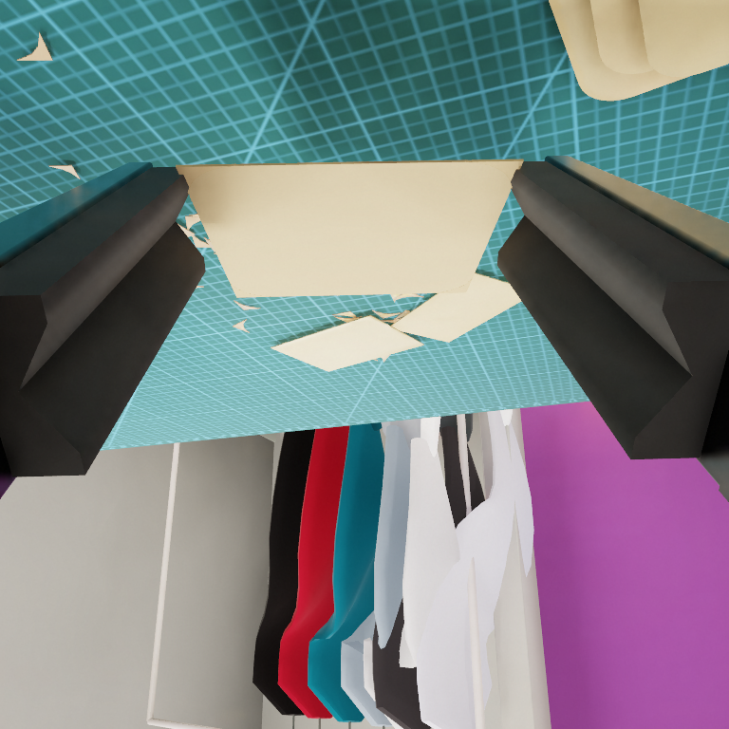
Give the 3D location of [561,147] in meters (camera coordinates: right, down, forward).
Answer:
(0.051, -0.056, 0.169)

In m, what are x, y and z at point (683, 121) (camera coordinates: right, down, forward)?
(0.079, -0.060, 0.160)

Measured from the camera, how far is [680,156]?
0.172 meters

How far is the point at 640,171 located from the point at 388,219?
0.089 metres

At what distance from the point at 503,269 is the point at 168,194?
2.44 inches

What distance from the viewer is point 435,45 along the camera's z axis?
138mm

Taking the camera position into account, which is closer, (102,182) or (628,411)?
(628,411)

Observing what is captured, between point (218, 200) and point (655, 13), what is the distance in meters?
0.090

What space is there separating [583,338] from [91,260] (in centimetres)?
6.1

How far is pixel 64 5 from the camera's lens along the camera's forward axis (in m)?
0.128

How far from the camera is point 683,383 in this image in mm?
65

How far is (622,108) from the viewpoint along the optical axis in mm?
156

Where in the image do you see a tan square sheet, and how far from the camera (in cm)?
(285, 230), 13.2 cm

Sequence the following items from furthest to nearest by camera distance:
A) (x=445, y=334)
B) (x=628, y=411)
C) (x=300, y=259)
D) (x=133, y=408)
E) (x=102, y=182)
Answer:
(x=133, y=408)
(x=445, y=334)
(x=300, y=259)
(x=102, y=182)
(x=628, y=411)

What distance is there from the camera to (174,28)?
0.437 feet

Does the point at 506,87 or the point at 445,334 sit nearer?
the point at 506,87

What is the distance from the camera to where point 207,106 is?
15.4 cm

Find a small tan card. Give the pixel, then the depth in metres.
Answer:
(364,330), 0.270 metres

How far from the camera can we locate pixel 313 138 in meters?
0.164
